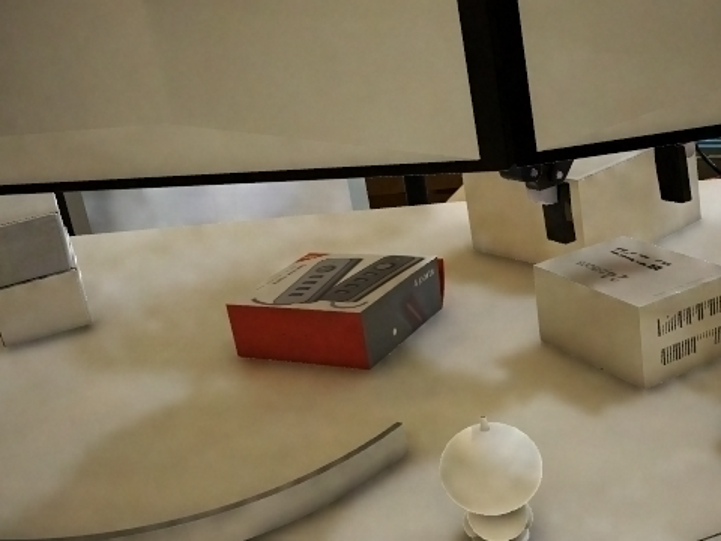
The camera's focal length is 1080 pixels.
Input: Work out how far the surface at (138, 398) is from the camera's viewpoint. (in mm)
Output: 772 mm
Input: Which has more distance from the camera: the white box @ (26, 242) or the small box @ (624, 280)?
Output: the white box
Input: Can you tell how far the surface at (708, 313) is from the camera? (in mm)
Output: 658 mm
Input: What's the range from the camera to the surface at (280, 538)? (in mm)
Output: 568 mm
Input: For this image, is the surface at (485, 218) less than 400 mm away from the camera? (yes/no)
Output: no
Input: How far do you reckon the small box @ (624, 280) is from the white box @ (26, 242)? (in mm)
Output: 500 mm
